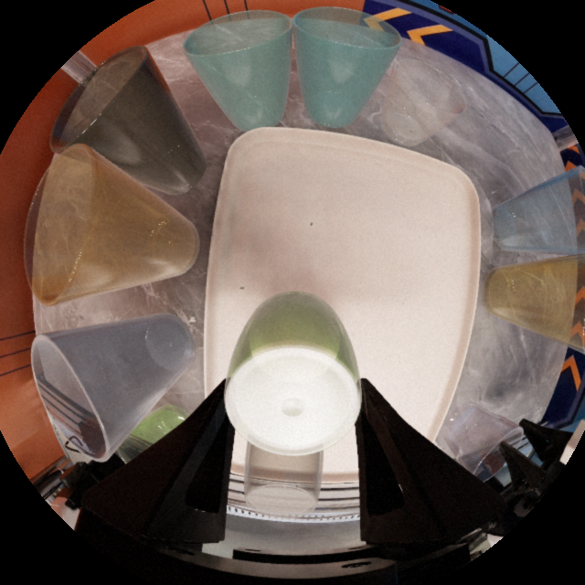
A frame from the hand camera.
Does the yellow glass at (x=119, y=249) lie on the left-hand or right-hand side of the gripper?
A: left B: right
A

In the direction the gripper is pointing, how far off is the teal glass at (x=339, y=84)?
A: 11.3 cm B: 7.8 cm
A

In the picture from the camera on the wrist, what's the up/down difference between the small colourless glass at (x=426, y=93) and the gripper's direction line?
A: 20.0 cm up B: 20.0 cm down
A

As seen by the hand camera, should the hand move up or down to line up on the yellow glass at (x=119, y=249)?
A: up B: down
A

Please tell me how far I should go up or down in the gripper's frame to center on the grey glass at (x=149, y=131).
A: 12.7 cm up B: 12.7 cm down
A

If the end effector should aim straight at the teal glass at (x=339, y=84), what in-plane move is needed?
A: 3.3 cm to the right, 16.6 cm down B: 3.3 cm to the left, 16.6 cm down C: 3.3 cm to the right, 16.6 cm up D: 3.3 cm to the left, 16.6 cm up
C

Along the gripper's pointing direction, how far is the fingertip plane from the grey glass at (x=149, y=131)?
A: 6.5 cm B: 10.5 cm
A

